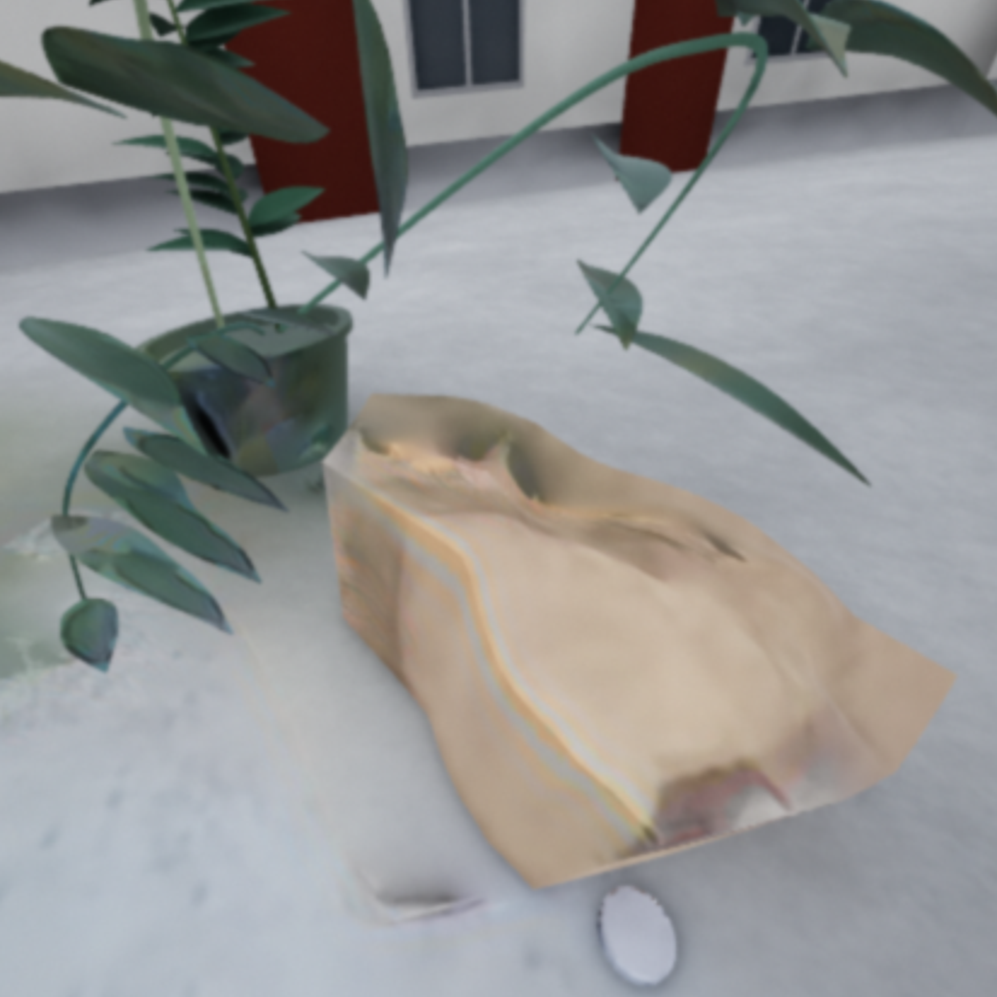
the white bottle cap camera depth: 245 mm
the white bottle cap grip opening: 38 mm
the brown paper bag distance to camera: 199 mm
